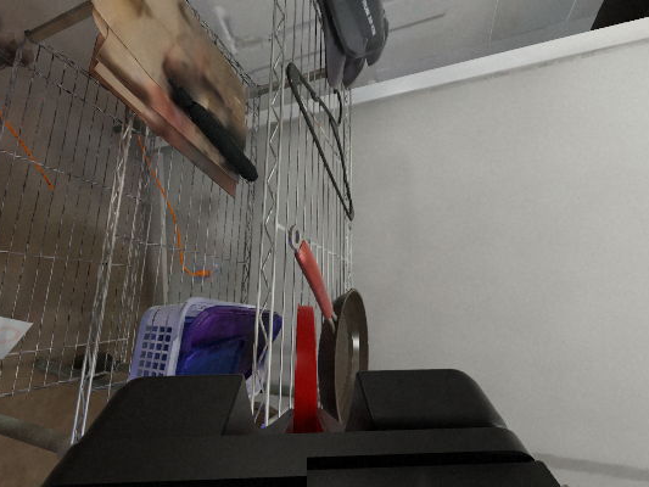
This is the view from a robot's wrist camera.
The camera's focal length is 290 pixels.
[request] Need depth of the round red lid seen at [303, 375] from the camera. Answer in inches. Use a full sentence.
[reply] The round red lid seen at [303, 375] lies at roughly 5.6 in from the camera.
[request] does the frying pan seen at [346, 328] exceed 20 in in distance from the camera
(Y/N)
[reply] Y
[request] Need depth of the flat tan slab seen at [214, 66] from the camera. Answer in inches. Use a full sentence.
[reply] The flat tan slab seen at [214, 66] appears at a camera distance of 28.1 in.
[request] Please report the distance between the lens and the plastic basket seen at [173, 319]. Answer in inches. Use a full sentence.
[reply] The estimated depth of the plastic basket seen at [173, 319] from the camera is 18.4 in.
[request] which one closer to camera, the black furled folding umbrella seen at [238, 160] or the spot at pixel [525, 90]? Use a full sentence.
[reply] Looking at the black furled folding umbrella seen at [238, 160] and the spot at pixel [525, 90], what sits nearer the lens is the black furled folding umbrella seen at [238, 160].
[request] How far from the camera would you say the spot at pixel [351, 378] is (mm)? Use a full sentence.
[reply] The estimated depth of the spot at pixel [351, 378] from the camera is 626 mm.
